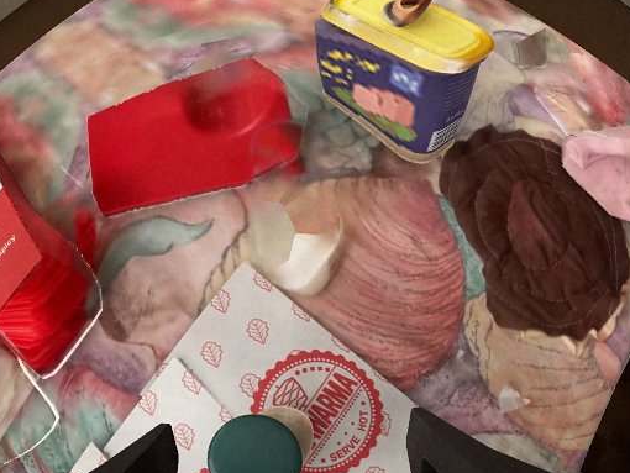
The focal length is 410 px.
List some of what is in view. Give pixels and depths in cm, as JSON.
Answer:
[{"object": "meat tin", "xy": [402, 93], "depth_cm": 25.6}]

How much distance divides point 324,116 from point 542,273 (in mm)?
206

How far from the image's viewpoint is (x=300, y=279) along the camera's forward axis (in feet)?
0.862

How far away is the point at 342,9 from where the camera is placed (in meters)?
0.249

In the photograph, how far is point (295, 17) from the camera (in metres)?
0.379

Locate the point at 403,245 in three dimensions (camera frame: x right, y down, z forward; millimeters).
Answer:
(60, 6, 276)

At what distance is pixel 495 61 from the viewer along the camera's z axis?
36.2 cm

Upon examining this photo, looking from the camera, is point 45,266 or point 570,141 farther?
point 570,141

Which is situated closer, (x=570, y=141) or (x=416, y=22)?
(x=416, y=22)

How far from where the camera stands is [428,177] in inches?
11.75

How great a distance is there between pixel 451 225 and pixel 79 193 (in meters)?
0.284

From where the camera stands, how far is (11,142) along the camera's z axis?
30.9 centimetres

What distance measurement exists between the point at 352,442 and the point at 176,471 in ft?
0.467

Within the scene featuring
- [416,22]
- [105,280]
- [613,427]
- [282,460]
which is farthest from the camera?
[613,427]

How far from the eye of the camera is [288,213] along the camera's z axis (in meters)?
0.284

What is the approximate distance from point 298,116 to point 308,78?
0.070 metres

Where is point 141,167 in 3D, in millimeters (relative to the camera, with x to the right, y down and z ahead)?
(-122, -50, 273)

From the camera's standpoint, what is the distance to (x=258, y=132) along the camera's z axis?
0.932 ft
